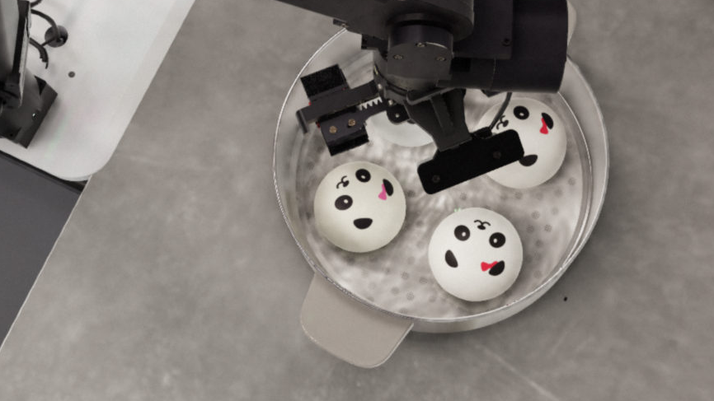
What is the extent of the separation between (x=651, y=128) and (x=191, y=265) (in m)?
0.375

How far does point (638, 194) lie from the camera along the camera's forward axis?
0.856m

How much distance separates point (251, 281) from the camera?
0.858 metres

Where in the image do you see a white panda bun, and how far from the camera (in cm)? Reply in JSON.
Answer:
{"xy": [478, 262], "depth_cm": 79.7}

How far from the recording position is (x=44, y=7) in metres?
0.914

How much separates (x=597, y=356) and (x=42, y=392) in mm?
421

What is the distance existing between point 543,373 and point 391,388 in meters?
0.115

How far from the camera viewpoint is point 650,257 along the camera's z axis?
2.770 feet

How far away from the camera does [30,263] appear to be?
1.645 meters

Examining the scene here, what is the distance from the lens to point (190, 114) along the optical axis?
2.924 feet

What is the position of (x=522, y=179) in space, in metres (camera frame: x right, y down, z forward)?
(0.124, -0.015, 0.828)

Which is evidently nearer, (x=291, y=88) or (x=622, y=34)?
(x=291, y=88)

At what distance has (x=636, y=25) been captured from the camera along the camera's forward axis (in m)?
0.886

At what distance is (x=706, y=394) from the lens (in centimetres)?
81.9

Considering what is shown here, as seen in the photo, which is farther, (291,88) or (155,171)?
(155,171)

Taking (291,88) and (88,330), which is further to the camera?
(88,330)

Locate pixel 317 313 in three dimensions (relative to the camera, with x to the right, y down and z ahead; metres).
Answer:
(-0.028, 0.079, 0.778)

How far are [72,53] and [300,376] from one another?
0.323 metres
